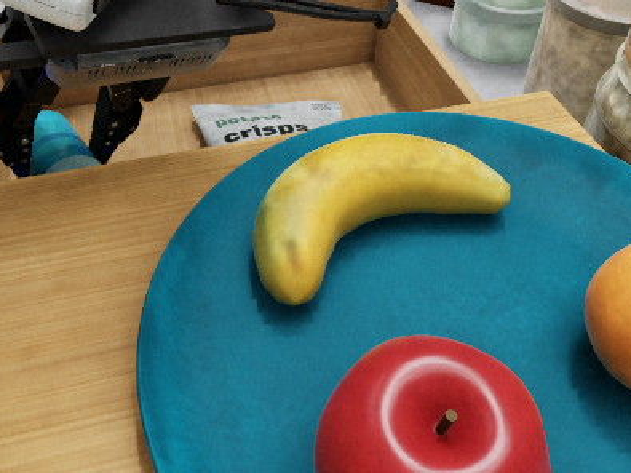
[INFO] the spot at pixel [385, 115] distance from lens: 13.3 inches
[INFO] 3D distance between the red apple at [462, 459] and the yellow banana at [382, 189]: 5.4 inches
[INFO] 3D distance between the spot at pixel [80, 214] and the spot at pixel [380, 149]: 6.1 inches
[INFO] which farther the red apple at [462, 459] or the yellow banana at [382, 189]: The yellow banana
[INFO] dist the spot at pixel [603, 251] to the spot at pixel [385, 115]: 5.0 inches
